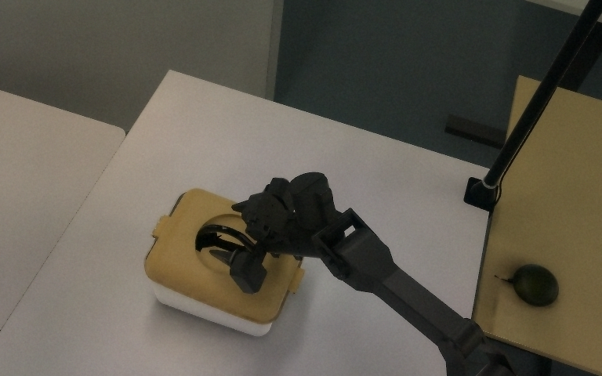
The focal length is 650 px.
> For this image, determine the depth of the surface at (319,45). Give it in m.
It's 2.78 meters away.
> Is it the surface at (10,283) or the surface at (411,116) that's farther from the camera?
The surface at (411,116) is the farther one.
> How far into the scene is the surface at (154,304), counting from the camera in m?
I'd say 1.20 meters.
